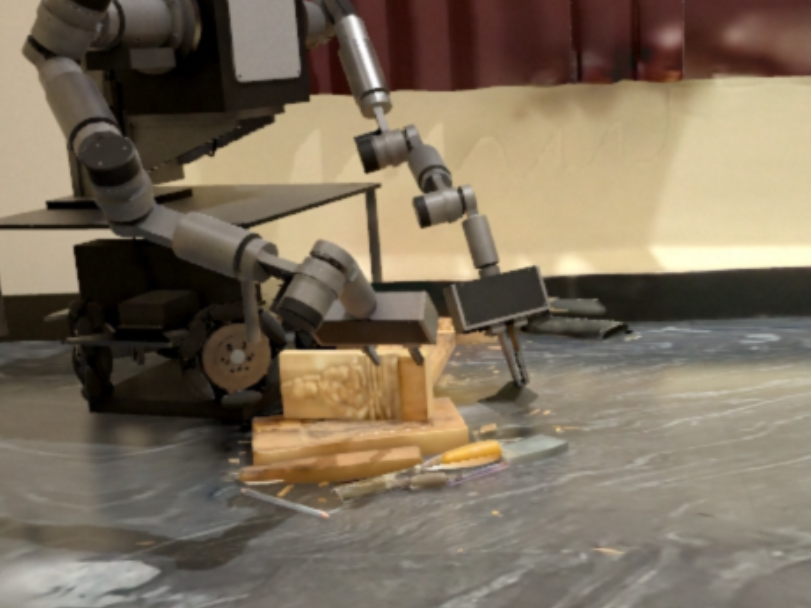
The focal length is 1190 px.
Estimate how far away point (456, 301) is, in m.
1.914
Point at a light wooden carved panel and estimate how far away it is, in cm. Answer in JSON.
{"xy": [326, 433], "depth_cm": 175.4}
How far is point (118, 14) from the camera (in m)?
1.668
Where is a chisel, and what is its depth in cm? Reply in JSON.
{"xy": [468, 459], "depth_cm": 166.7}
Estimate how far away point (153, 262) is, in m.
2.057
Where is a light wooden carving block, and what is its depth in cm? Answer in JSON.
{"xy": [363, 396], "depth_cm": 179.1}
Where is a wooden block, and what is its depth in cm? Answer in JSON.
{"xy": [345, 470], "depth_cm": 164.8}
